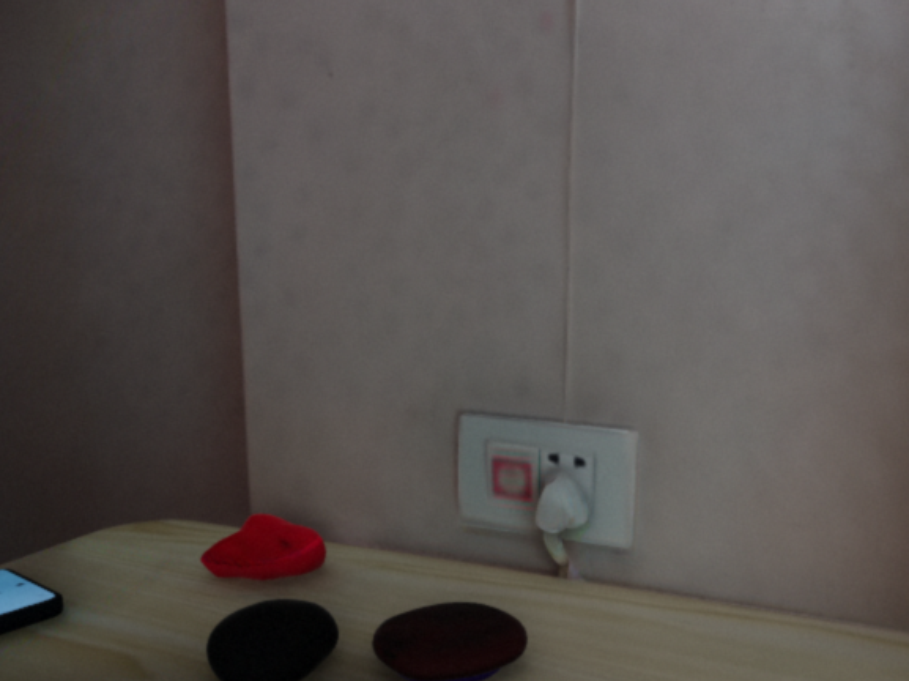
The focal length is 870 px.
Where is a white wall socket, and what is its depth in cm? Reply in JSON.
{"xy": [501, 478], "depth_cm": 55.6}
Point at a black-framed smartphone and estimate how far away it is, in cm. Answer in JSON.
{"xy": [18, 593], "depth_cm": 48.5}
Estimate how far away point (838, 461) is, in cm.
48.8
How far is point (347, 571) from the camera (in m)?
0.557
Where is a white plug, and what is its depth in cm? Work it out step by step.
Location: (566, 506)
Edges: (552, 477), (565, 529)
Size in the image = sqrt((565 - 552)^2 + (529 - 477)^2) = 54 px
True size ≈ 3.2 cm
Distance = focal length * true size / size in the image = 870 * 3.2 / 54 = 51.6 cm
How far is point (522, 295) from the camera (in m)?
0.540
